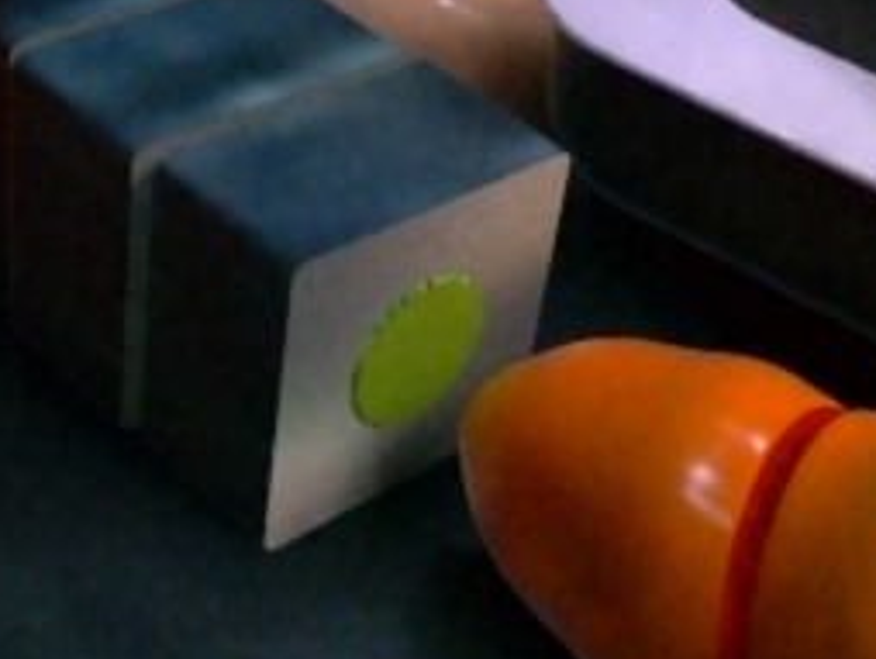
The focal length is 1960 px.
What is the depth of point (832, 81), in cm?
22.6
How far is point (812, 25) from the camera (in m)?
0.236
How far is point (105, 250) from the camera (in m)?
0.203
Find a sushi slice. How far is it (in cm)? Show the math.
Location: (294, 415)
Endpoints: (141, 379), (558, 226)
Apparent size = √((558 − 141)² + (379 − 226)²) = 444 px
True size ≈ 4.7 cm
Distance = focal length × true size / apparent size = 1960 × 4.7 / 444 = 20.7 cm
